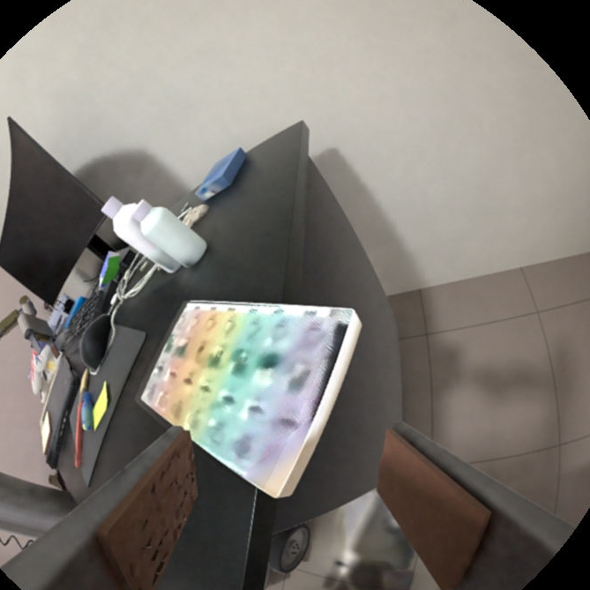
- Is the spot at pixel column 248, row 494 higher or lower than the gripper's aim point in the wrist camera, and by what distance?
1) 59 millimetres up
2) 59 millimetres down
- 2)
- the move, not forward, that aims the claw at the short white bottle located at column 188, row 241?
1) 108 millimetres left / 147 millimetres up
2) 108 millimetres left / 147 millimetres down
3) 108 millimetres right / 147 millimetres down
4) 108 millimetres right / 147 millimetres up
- 1)
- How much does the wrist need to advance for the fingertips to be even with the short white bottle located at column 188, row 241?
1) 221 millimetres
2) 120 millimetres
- 1)
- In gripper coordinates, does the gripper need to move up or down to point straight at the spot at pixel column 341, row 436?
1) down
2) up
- 1)
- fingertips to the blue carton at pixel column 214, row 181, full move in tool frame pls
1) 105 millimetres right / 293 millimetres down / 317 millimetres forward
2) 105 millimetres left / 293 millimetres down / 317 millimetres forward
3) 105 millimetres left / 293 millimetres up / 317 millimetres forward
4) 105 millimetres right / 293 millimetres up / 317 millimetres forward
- 3)
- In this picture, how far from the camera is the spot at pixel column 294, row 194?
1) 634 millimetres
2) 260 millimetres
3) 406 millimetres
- 2)
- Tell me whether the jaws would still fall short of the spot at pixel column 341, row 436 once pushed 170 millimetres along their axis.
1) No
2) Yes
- 2)
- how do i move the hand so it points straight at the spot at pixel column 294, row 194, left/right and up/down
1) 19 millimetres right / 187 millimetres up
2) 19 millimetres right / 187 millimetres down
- 1)
